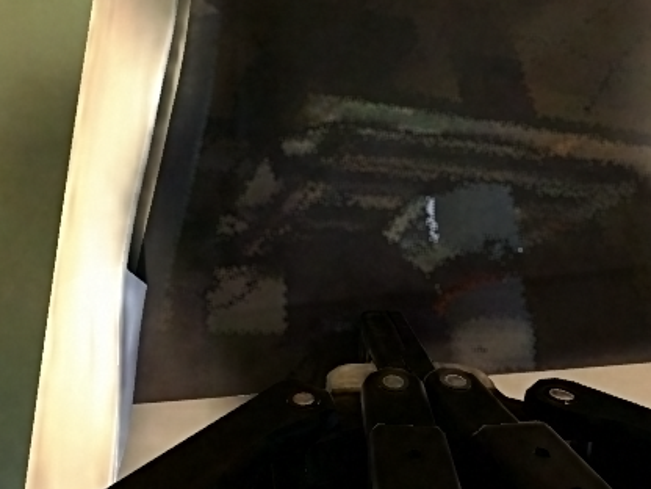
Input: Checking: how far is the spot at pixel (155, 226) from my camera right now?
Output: About 20.5 centimetres.
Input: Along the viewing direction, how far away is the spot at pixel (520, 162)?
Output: Somewhere near 18.9 centimetres.
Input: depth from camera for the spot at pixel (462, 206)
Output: The depth is 18.8 centimetres.
